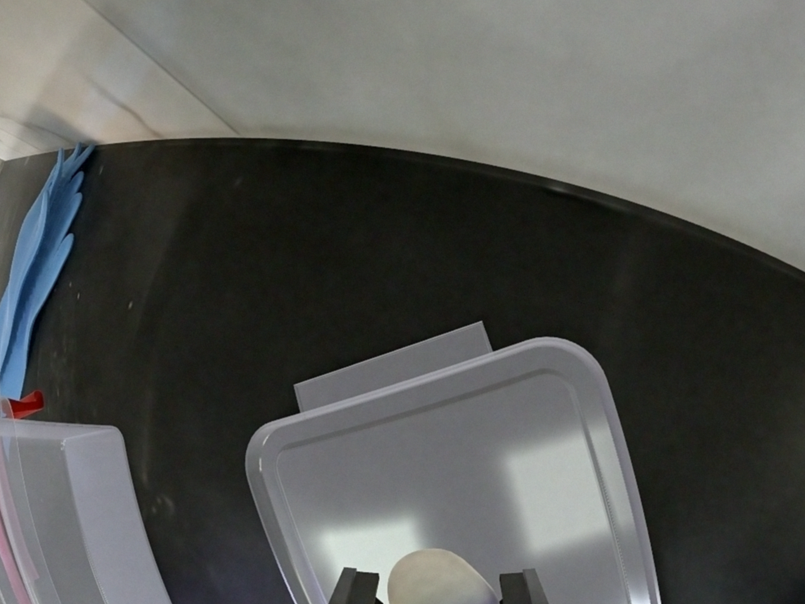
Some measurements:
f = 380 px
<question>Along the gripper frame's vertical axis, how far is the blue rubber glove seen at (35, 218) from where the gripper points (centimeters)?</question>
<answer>up by 17.4</answer>
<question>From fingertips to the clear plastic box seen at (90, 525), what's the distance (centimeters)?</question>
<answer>18.3</answer>
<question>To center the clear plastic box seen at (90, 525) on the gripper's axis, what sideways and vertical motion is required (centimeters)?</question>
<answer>left by 18.2, down by 1.6</answer>
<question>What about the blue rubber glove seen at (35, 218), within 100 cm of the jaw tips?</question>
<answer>Yes.</answer>
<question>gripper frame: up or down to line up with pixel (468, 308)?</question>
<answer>up</answer>
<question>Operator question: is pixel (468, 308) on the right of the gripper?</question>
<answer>Yes.</answer>
